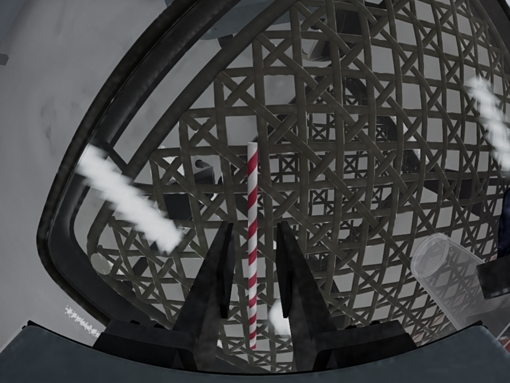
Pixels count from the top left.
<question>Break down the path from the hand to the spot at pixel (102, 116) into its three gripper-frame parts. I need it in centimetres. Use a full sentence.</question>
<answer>In the end effector's own frame, reaching the spot at pixel (102, 116) takes a move of 12.4 cm to the left, 8.6 cm up and 3.9 cm forward.</answer>
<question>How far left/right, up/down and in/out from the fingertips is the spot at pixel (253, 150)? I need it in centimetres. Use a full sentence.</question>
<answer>Reaching the spot at pixel (253, 150) means the fingers travel 0.1 cm to the left, 5.4 cm up and 2.4 cm forward.</answer>
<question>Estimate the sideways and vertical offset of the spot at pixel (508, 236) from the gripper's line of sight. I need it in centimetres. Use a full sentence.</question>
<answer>In its own frame, the gripper should go toward the spot at pixel (508, 236) by 31.9 cm to the right and 3.0 cm down.</answer>
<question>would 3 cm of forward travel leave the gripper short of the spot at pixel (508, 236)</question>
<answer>No.</answer>
